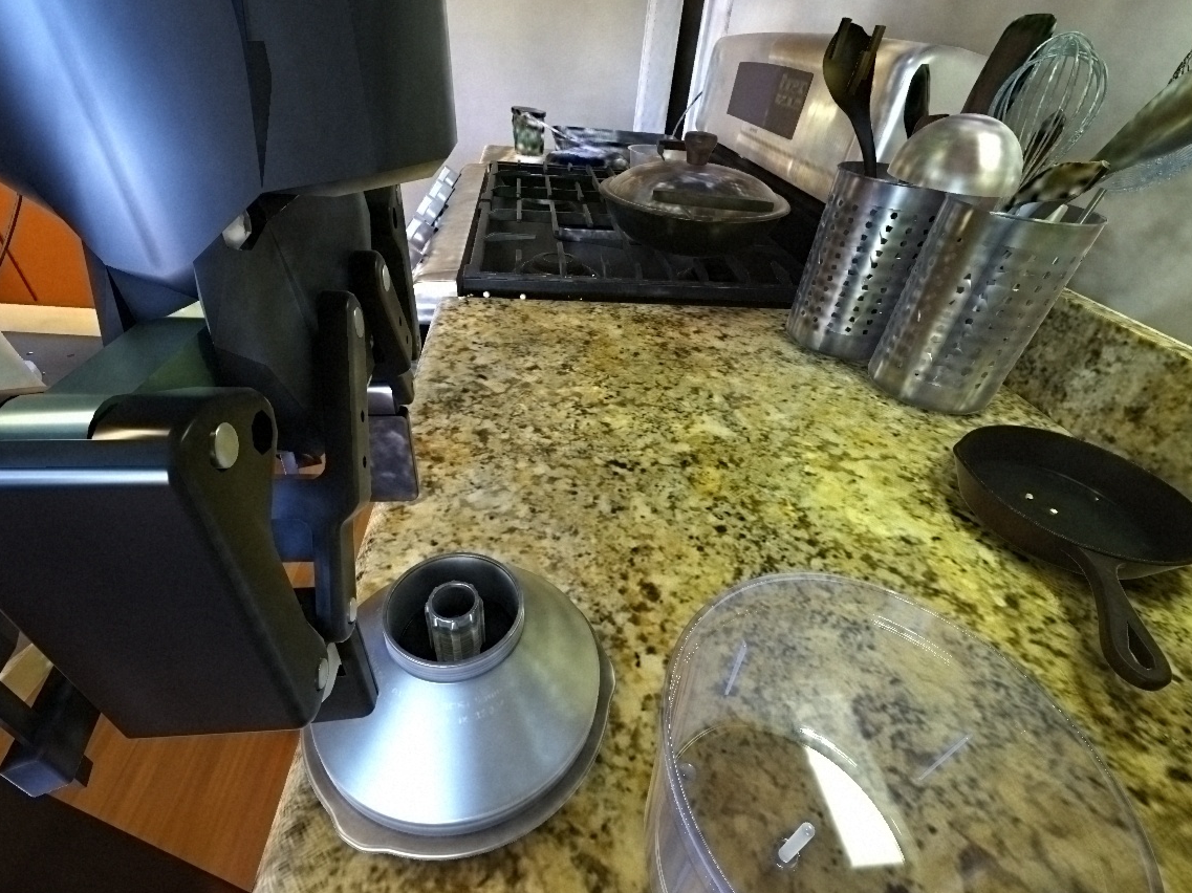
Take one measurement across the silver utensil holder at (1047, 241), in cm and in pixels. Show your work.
Physical size ≈ 12.4 cm
Edge pixels: (913, 268), (1039, 325)
Apparent size = √((1039 - 913)² + (325 - 268)²) = 138 px
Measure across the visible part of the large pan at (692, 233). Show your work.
Physical size ≈ 21.9 cm
Edge pixels: (611, 215), (770, 231)
Apparent size = √((770 - 611)² + (231 - 215)²) = 160 px
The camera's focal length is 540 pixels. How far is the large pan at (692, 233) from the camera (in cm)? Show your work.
Depth = focal length · physical size / apparent size = 540 · 21.9 / 160 = 73.9 cm
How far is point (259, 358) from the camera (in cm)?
7.9
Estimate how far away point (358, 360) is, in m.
0.104
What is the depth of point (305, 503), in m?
0.100
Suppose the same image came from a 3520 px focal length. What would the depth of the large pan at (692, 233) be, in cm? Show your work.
Depth = focal length · physical size / apparent size = 3520 · 21.9 / 160 = 481.8 cm
